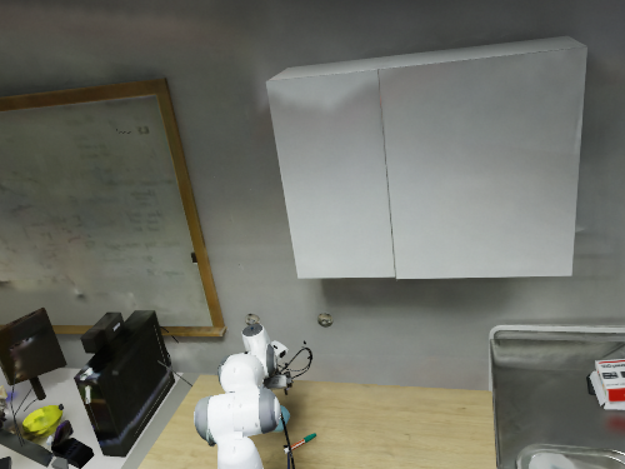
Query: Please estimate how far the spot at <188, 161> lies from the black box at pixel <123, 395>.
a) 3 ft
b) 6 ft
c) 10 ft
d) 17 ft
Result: a
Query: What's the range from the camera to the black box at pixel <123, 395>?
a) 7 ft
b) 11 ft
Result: a
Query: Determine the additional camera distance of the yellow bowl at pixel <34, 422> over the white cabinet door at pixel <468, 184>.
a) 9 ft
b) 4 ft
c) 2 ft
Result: c
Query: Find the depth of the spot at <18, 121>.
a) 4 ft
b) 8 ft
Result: b
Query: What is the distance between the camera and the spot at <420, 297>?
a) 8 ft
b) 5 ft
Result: a
